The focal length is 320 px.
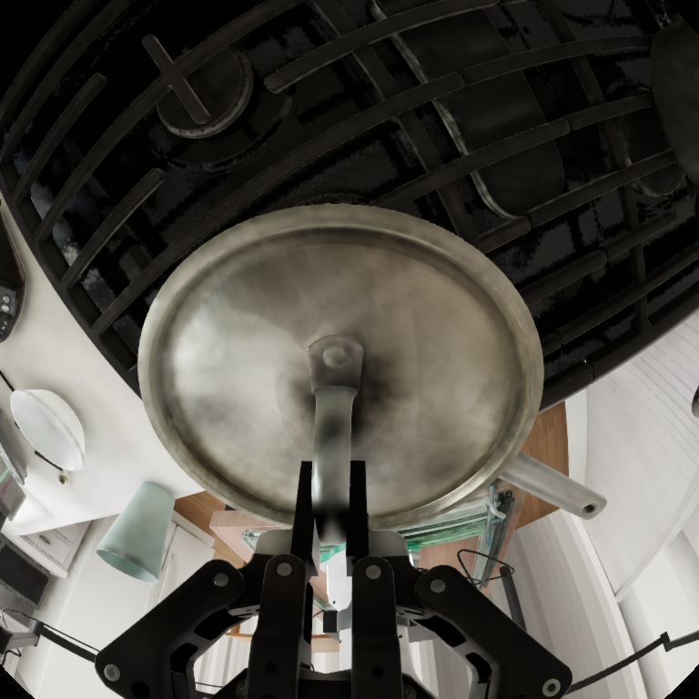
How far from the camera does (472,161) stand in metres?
0.160

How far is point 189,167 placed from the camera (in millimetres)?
213

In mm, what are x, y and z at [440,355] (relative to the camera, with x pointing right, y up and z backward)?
(35, -2, -119)

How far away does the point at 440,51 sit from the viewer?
0.491 ft

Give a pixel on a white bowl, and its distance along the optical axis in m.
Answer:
(47,416), 0.311 m

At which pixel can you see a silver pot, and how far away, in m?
(590, 501), 0.174 m

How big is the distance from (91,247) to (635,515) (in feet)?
6.143

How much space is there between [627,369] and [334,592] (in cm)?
107.9

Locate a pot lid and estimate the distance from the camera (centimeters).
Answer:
[277,318], 11.3 centimeters

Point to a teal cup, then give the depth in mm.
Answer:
(140, 520), 305 mm

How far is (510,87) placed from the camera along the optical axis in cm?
15.9

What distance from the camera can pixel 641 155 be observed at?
0.556 feet

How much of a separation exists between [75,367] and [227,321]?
31.0cm

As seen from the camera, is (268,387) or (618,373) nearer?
(268,387)

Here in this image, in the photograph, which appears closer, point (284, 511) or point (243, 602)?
point (243, 602)

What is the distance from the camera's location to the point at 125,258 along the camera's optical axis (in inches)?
8.82

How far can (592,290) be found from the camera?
0.257 meters

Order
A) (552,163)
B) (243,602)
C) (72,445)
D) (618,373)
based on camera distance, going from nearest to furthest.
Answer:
(243,602) < (552,163) < (72,445) < (618,373)

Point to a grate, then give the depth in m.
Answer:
(641, 329), 0.217 m

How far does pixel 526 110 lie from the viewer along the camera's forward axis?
167 millimetres

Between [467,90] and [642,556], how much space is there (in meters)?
1.911

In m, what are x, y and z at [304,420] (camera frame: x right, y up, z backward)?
(-0.018, -0.029, -0.127)
